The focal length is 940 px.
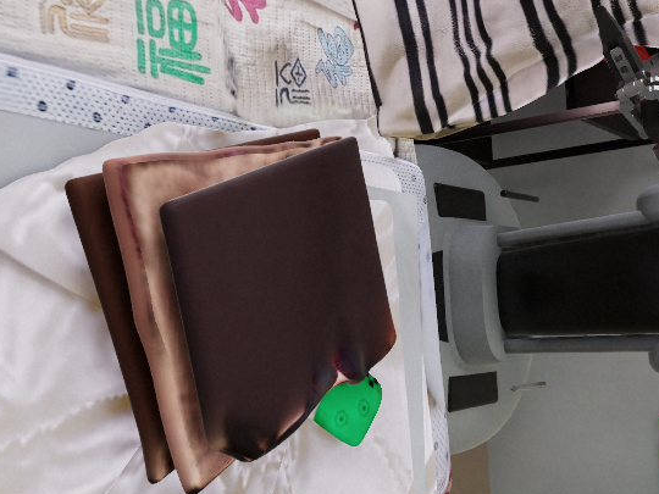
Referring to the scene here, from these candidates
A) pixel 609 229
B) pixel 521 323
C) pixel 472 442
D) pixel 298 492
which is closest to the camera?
pixel 298 492

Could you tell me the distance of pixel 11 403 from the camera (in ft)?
2.395

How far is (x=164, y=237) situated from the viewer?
0.755 meters

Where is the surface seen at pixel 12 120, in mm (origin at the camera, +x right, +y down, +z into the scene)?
(-252, -101, 757)

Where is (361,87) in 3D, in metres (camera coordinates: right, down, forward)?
(0.040, -0.198, 1.162)

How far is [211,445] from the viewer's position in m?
0.757

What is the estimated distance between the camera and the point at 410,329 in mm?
1178

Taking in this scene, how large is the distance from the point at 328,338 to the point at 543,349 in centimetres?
70.5

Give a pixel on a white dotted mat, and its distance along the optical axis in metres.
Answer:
(132, 114), 0.861 metres

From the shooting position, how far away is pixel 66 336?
0.774 meters

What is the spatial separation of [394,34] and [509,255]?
766 mm

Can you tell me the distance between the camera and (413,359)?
117.6 centimetres

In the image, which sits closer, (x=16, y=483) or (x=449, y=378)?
(x=16, y=483)

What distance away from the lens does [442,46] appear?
86.8 cm

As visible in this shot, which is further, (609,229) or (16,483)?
(609,229)

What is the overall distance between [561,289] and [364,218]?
0.558 meters

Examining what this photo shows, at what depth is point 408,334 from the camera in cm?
117.2

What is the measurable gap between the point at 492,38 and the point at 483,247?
0.768 meters
